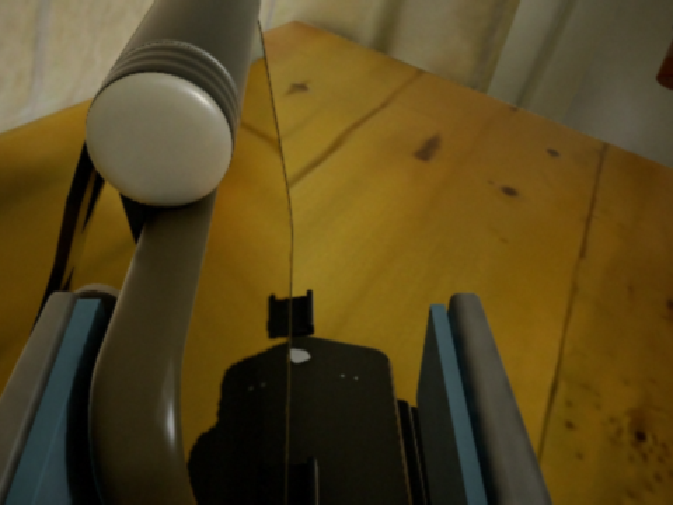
What's the range from the camera to pixel [516, 80]? Round it.

103 cm

Find the distance between pixel [79, 429] and the camera. Round it.

9 cm

How far does pixel [174, 352] lie from the point of view of this shot? Round it.

8 cm

Please report the distance between the lens and pixel [163, 324]. Round it.

8 cm

How far off is pixel [391, 234] from whoever took this picture? Round it.

35 cm

Pixel [42, 392] and pixel [16, 195]: which of them is farther from the lens?

pixel [16, 195]

Distance between pixel [174, 352] and pixel [16, 195] please
Round it.

24 cm

